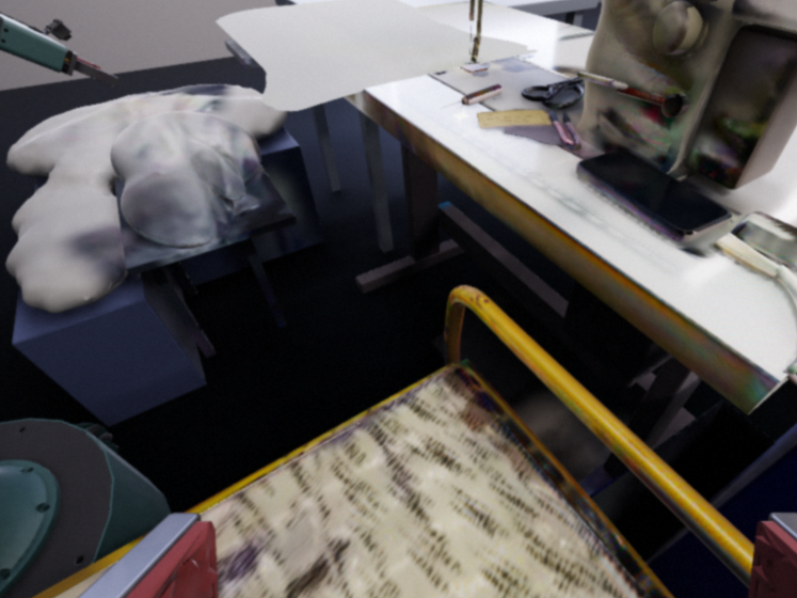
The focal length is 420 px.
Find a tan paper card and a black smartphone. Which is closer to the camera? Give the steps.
Tan paper card: pixel (503, 119), depth ≈ 52.7 cm
Black smartphone: pixel (679, 201), depth ≈ 37.4 cm
Comparison: 37.4 < 52.7
Closer: black smartphone
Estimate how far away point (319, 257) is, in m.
1.50
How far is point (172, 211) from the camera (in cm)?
84.5
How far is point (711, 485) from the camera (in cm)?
82.3
